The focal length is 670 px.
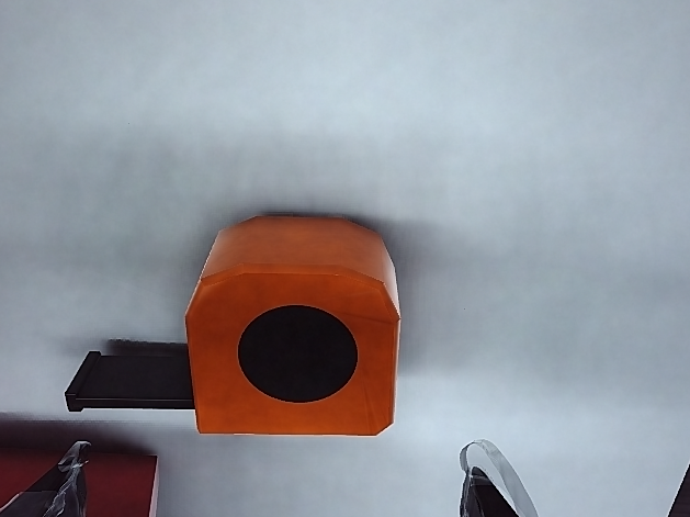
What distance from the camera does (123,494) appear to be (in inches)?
7.00

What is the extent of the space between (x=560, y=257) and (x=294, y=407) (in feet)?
0.24

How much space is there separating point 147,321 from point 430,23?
101 millimetres

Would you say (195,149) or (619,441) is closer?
(195,149)

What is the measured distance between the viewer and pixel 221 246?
150 mm

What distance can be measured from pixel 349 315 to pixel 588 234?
64 millimetres

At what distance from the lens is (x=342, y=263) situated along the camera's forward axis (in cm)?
13.8

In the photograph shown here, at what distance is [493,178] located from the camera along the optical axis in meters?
0.15

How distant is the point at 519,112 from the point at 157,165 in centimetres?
8.2

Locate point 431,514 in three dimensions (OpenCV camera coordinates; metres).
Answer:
(0.027, 0.079, 0.207)

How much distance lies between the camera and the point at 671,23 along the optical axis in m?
0.14

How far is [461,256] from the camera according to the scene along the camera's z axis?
0.539ft

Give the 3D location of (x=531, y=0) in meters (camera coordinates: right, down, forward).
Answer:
(0.038, -0.053, 0.136)

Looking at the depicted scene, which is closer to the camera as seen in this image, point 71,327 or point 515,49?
point 515,49

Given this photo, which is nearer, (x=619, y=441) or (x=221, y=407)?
(x=221, y=407)

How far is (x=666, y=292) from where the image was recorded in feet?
0.55

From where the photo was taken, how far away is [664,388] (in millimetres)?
183
